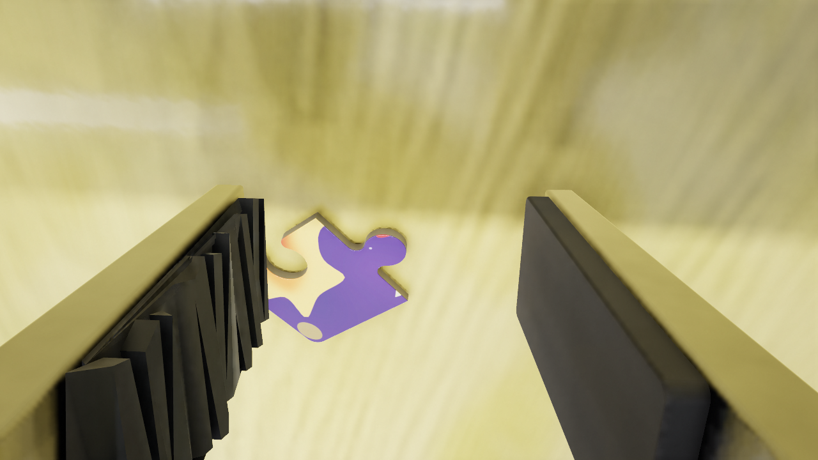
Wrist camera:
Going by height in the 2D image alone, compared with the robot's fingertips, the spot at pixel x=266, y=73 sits higher.
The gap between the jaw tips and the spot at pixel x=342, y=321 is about 59 millimetres.
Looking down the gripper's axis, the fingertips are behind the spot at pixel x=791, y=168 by 22 millimetres.
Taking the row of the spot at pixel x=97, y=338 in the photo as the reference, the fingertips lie above it.
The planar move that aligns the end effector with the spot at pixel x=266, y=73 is 22 millimetres left and 24 millimetres up.
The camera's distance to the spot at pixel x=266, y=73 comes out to 103 millimetres.
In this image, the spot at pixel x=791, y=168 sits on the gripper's right.
